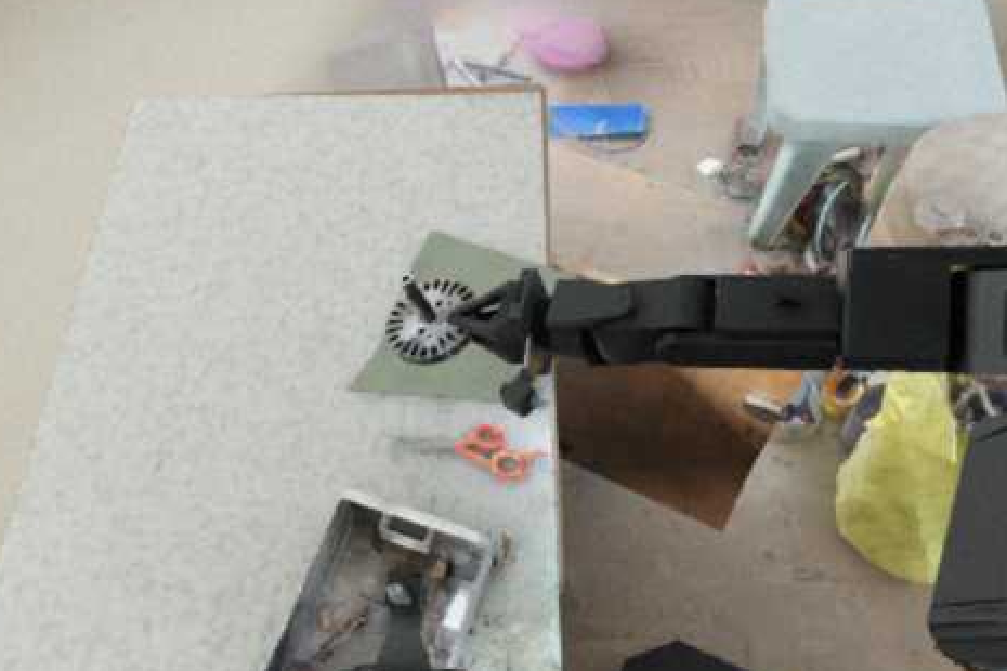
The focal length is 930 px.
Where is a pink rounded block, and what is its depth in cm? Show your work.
Location: (559, 42)
Endpoints: (535, 45), (605, 45)
Apparent size = 605 - 535 = 70 px
True size: about 18.4 cm
Distance = focal length * true size / apparent size = 930 * 18.4 / 70 = 244.5 cm
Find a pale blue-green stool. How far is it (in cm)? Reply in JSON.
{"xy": [826, 42], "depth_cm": 184.6}
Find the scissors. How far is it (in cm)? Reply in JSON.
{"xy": [434, 444], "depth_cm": 105.7}
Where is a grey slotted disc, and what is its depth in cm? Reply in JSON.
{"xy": [416, 321], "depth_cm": 99.7}
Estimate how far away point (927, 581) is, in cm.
160.7
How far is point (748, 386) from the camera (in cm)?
121.4
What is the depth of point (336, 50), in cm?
261.8
